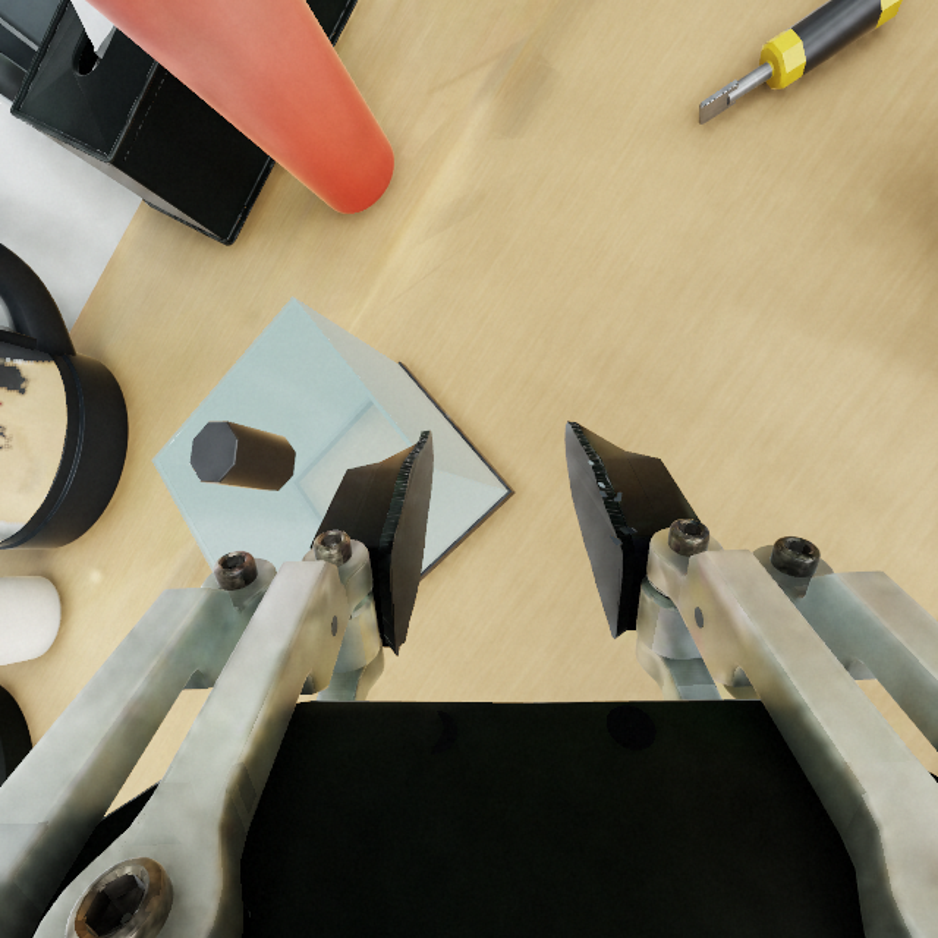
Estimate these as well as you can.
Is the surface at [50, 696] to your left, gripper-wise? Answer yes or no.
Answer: yes
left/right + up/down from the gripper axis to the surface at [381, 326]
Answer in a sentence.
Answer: To center the surface at [381, 326] on the tool axis, the gripper moves 68 millimeters to the left and 13 millimeters down.
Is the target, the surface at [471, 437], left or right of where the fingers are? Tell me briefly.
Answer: Easy: left.
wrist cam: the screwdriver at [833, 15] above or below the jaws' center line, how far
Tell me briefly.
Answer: Estimate: 127 millimeters up.
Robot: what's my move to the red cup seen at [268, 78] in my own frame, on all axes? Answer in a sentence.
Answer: It's 106 millimeters to the left, 105 millimeters up and 165 millimeters forward.
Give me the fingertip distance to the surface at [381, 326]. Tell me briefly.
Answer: About 206 millimeters from the surface at [381, 326].
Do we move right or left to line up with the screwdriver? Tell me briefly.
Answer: Confirmed: right.
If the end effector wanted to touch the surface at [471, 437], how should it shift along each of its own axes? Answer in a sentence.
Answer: In the gripper's frame, the offset from the fingertips to the surface at [471, 437] is 11 millimeters to the left, 61 millimeters down and 134 millimeters forward.
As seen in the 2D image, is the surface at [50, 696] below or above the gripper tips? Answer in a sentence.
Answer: The surface at [50, 696] appears below the gripper tips in the 2D image.
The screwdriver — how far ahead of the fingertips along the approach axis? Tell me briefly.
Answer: Close to 170 millimeters.
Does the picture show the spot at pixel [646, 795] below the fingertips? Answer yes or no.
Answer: Yes.
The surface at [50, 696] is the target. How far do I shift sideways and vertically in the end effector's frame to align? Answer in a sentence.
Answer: To line the gripper up with the surface at [50, 696] in its own frame, it should move 325 millimeters to the left and 273 millimeters down.
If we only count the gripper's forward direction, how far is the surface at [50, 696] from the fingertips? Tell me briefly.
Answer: Around 125 millimeters forward.
